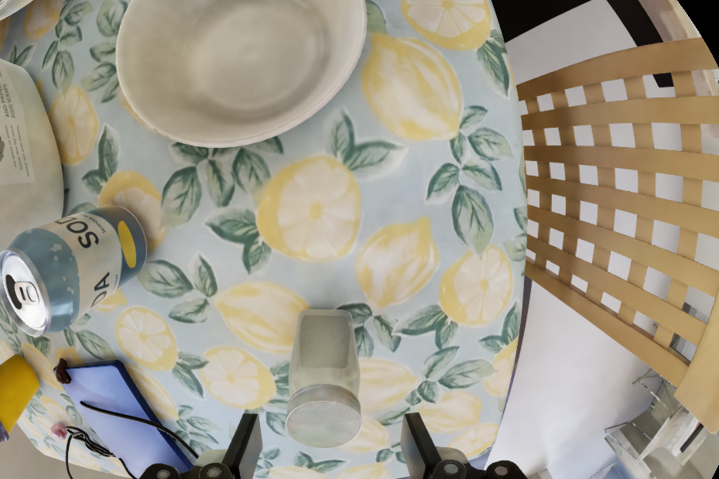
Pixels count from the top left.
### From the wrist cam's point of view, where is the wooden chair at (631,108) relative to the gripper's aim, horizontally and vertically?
0.345 m to the right, then 0.248 m up.

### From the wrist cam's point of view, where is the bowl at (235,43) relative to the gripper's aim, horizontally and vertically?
0.065 m to the left, then 0.227 m up.

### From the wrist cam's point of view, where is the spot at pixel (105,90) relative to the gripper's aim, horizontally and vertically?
0.185 m to the left, then 0.217 m up.

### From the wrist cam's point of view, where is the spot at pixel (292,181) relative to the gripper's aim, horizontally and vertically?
0.026 m to the left, then 0.127 m up.

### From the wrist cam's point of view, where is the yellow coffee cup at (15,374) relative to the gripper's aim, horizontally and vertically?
0.426 m to the left, then 0.085 m down.

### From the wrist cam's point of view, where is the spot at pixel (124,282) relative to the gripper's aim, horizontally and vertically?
0.153 m to the left, then 0.057 m up.

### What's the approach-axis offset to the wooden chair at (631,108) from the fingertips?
Roughly 0.079 m.

